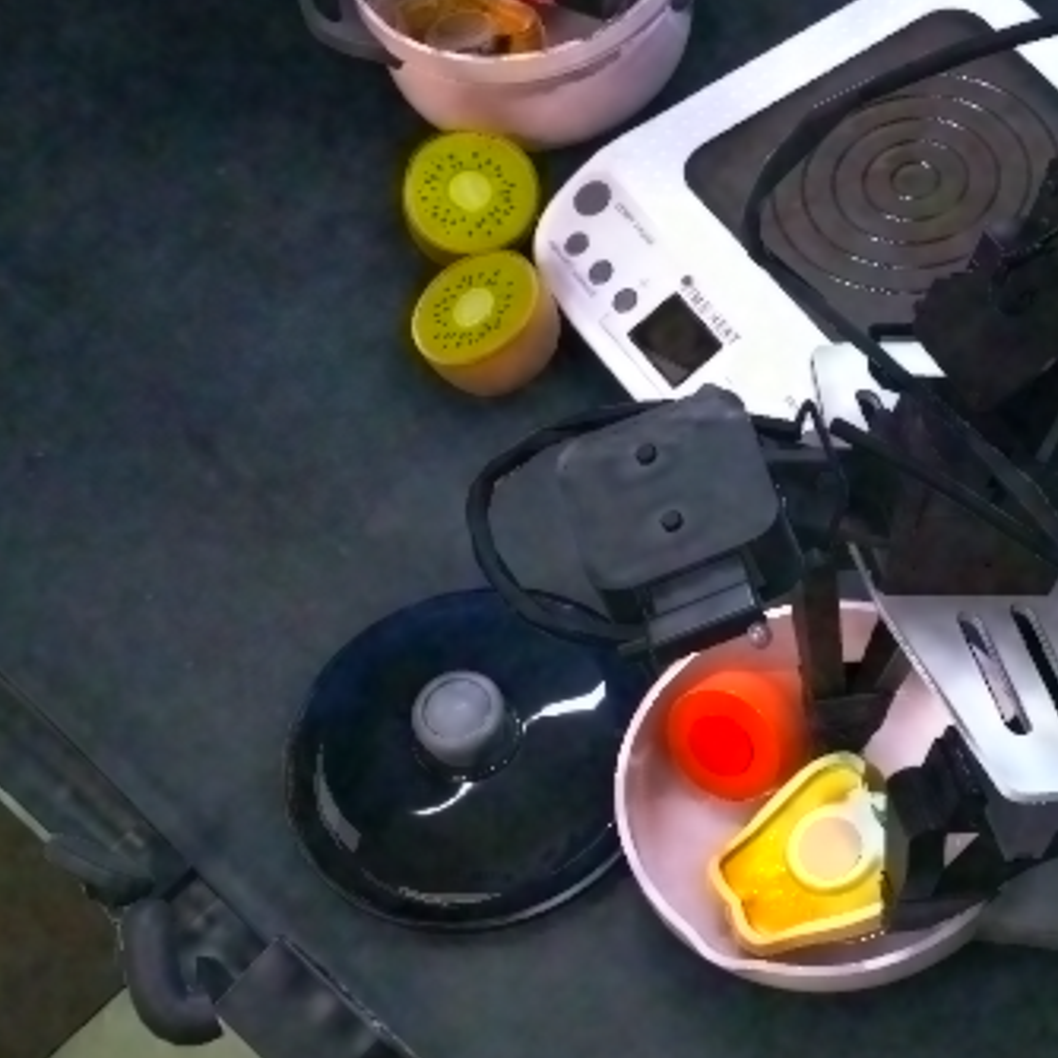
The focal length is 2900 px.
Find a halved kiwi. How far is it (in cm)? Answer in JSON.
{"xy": [492, 175], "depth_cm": 93.7}
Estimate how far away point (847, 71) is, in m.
0.93
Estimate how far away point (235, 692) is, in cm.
87.5
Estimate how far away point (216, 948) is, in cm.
82.7
